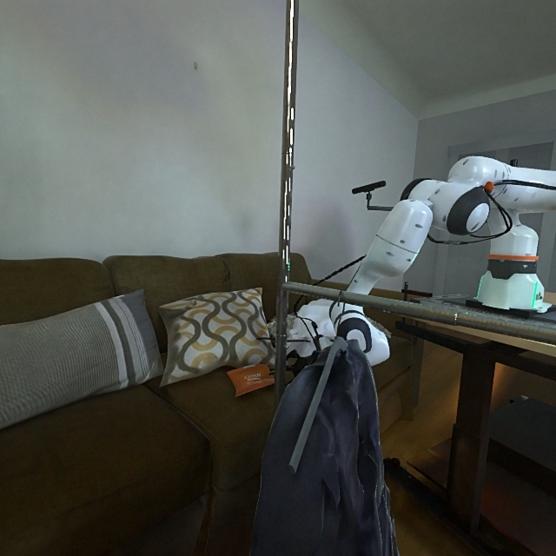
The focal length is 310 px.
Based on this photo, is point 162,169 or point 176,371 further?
point 162,169

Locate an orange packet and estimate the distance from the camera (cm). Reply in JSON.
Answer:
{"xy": [254, 375], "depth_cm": 99.0}

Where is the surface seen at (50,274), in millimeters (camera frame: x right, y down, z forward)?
(-776, -13, 1047)

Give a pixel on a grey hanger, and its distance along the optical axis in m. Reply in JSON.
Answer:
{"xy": [298, 452], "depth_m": 0.378}

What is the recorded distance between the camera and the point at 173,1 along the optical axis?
4.950 feet

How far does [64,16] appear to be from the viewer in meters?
1.214

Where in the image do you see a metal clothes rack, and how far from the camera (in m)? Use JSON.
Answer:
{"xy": [291, 15], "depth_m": 0.551}

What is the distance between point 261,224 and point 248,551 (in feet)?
5.565

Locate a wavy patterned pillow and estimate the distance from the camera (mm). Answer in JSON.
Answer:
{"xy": [228, 332], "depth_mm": 1083}

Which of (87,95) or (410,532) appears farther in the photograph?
(87,95)

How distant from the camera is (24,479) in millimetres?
609

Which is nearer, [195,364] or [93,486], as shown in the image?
[93,486]

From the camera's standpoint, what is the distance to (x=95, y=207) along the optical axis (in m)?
1.370

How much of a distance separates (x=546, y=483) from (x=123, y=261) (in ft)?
5.659

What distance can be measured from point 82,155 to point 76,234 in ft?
1.096

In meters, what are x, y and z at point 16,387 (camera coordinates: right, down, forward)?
(-0.672, 0.282, 0.786)

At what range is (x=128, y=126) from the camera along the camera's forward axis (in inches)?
56.17

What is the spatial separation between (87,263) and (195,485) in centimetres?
88.5

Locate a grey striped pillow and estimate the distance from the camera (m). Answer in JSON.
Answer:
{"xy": [67, 353], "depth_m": 0.867}

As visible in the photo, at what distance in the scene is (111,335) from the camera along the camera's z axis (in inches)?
38.43

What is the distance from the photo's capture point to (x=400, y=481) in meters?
1.136

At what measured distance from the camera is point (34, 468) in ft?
2.091
